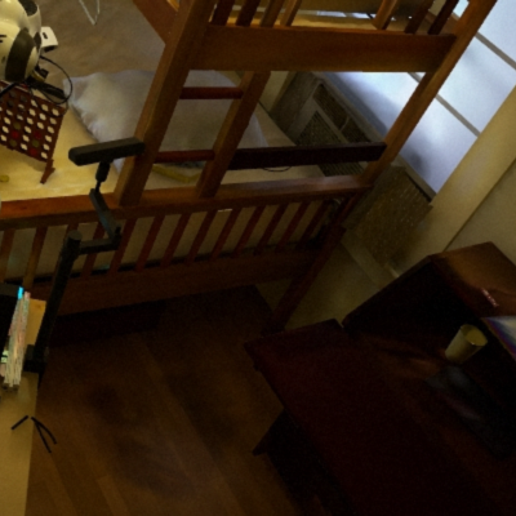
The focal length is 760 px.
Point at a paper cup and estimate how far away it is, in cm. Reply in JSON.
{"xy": [474, 337], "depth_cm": 234.2}
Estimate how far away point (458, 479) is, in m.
2.031
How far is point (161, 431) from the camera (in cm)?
282.6
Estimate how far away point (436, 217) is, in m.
2.603
